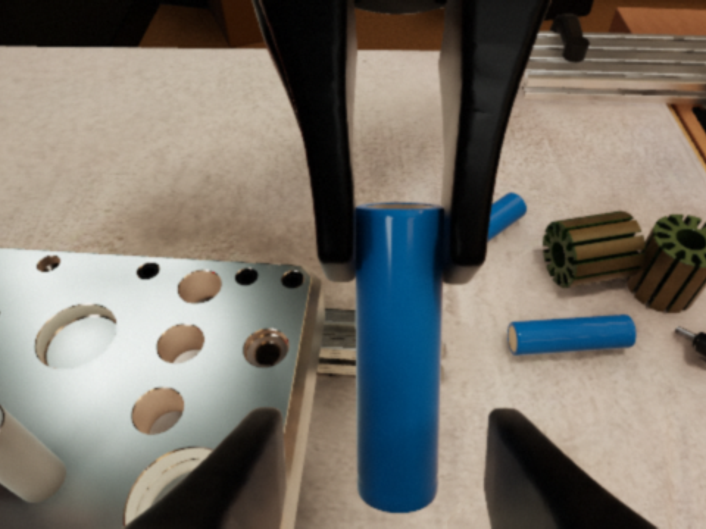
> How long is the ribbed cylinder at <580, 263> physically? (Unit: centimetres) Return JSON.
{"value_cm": 5.6}
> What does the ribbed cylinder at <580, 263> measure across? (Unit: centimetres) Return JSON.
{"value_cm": 3.8}
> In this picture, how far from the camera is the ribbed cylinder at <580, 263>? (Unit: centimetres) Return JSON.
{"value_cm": 31.2}
